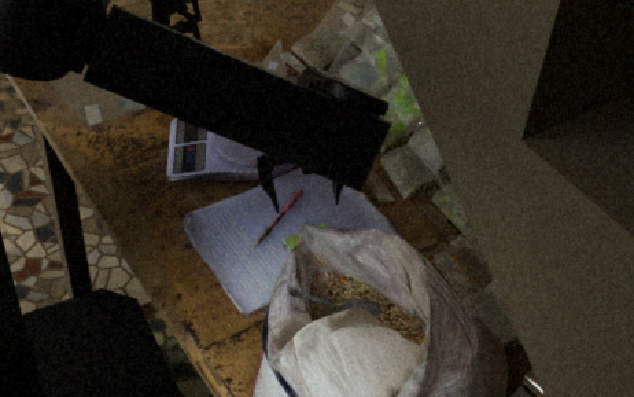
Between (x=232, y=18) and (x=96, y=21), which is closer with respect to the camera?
(x=96, y=21)

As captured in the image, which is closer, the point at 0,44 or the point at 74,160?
the point at 0,44

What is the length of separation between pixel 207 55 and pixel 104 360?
1129mm

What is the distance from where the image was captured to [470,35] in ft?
2.81

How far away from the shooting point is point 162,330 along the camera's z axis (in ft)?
7.51

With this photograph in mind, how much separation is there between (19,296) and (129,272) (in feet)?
0.92

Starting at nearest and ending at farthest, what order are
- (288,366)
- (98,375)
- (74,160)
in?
(288,366) → (74,160) → (98,375)

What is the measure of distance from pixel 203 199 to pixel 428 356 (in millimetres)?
606

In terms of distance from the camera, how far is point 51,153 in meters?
1.92

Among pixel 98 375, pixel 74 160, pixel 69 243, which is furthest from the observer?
pixel 69 243

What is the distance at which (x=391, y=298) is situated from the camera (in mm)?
1355

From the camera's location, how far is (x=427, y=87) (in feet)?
3.10

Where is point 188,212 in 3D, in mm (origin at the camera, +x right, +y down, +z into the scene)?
(-213, 23, 1541)

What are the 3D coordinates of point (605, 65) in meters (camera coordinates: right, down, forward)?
(0.260, -0.120, 0.849)

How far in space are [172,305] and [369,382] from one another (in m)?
0.40

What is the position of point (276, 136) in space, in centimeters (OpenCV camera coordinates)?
(-4.4, -6.7, 100.4)

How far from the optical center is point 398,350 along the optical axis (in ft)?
3.59

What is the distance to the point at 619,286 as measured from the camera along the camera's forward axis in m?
0.81

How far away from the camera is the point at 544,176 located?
84.1cm

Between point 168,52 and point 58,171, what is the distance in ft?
3.54

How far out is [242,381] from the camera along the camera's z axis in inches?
51.74

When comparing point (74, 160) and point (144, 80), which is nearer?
point (144, 80)

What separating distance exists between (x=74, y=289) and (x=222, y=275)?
90.3 cm
